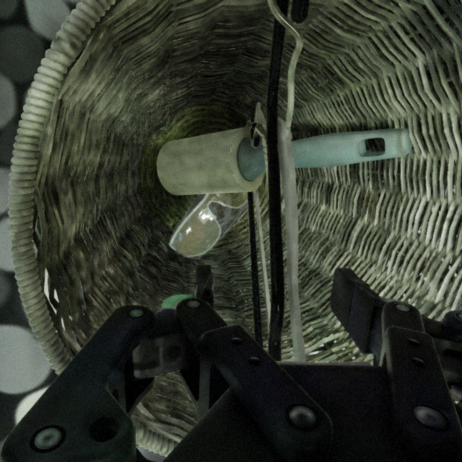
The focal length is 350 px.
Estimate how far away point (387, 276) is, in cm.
28.1
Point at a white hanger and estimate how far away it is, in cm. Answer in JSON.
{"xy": [287, 150], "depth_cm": 17.2}
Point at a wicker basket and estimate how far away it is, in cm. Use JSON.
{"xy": [337, 44], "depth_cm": 23.8}
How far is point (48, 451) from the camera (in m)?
0.064
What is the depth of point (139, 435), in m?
0.177
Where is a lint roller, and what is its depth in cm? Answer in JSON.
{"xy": [180, 162], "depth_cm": 36.1}
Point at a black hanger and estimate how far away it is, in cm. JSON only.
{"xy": [273, 348], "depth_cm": 17.0}
